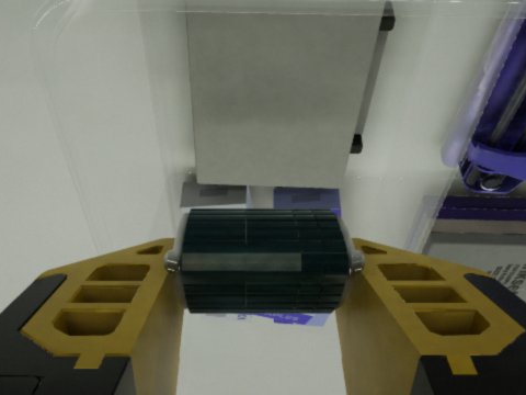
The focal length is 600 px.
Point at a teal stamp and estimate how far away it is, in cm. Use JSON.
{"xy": [258, 250], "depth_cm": 11.9}
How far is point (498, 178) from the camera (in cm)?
21.8
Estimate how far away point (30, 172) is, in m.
0.261
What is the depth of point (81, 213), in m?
0.283
